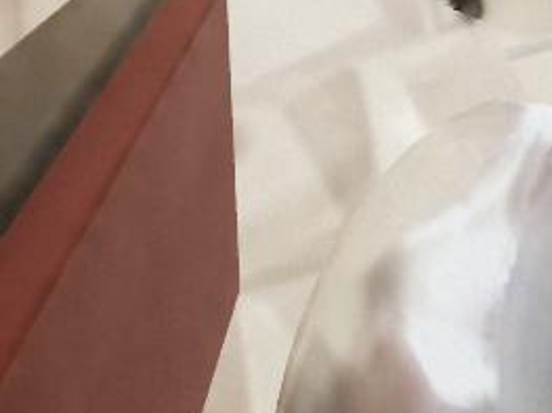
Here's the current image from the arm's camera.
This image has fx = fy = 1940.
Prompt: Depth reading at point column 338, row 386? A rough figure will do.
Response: 21 centimeters

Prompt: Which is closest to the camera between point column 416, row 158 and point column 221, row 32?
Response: point column 221, row 32

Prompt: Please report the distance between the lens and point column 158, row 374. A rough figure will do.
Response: 10 centimeters

